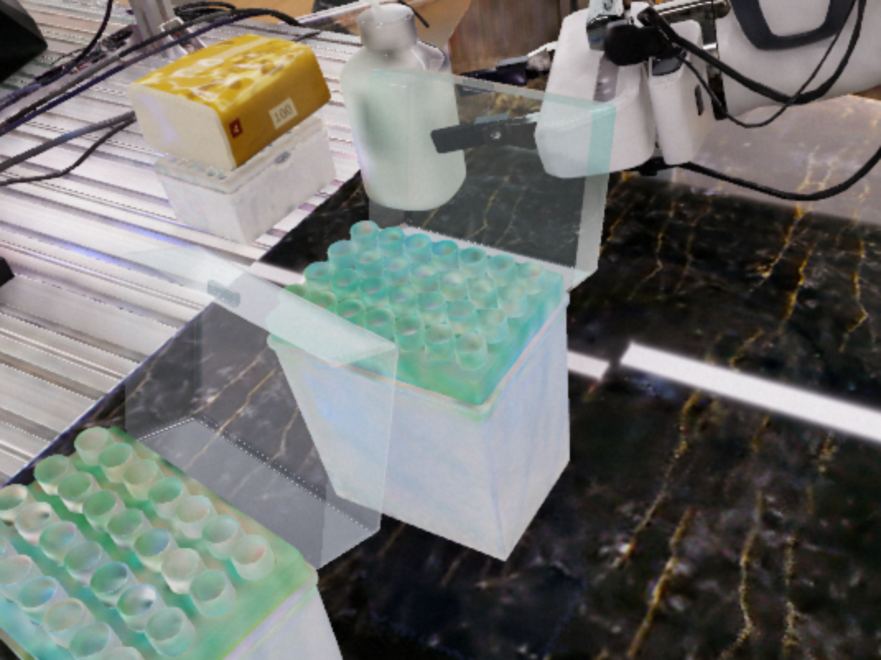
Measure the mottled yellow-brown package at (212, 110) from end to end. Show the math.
True size ≈ 14.6 cm
Edge pixels: (146, 142), (317, 61)
Size in pixels = √((317 - 146)² + (142 - 61)²) = 189 px
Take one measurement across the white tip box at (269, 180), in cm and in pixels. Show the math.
True size ≈ 13.6 cm
Edge pixels: (169, 202), (333, 167)
Size in pixels = √((333 - 169)² + (202 - 167)²) = 168 px
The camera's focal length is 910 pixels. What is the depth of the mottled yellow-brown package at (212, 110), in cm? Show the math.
Distance = focal length × true size / size in pixels = 910 × 14.6 / 189 = 70.3 cm
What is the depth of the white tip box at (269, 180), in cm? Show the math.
Distance = focal length × true size / size in pixels = 910 × 13.6 / 168 = 73.7 cm
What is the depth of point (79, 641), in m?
0.307
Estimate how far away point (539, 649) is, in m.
0.452
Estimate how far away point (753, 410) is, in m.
0.557
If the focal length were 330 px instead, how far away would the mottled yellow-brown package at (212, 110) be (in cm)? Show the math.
Distance = focal length × true size / size in pixels = 330 × 14.6 / 189 = 25.5 cm
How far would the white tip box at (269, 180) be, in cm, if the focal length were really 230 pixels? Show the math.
Distance = focal length × true size / size in pixels = 230 × 13.6 / 168 = 18.6 cm
